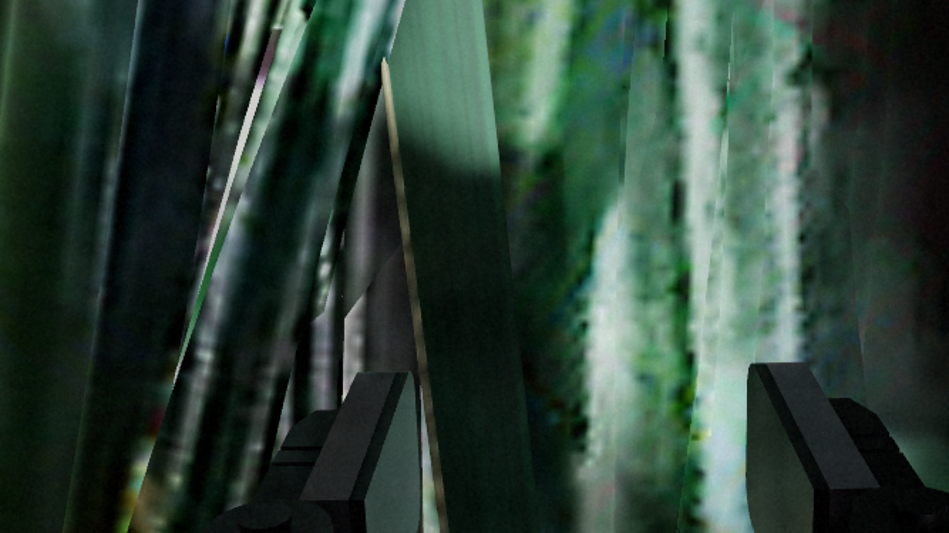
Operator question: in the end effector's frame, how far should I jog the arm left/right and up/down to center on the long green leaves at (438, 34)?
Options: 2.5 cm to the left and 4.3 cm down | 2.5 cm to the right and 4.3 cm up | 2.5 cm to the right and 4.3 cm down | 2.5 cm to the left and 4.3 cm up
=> 2.5 cm to the left and 4.3 cm up
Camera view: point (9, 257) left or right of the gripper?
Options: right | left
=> left
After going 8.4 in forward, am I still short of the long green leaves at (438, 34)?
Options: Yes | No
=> No
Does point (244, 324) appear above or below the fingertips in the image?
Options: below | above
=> above
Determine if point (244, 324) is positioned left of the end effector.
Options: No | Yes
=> Yes
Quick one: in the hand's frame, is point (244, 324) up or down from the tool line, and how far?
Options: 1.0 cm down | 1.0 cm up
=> 1.0 cm down
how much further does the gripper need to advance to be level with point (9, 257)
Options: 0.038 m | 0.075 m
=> 0.075 m
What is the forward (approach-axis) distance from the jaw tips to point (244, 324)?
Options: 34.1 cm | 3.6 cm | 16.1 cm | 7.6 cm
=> 7.6 cm
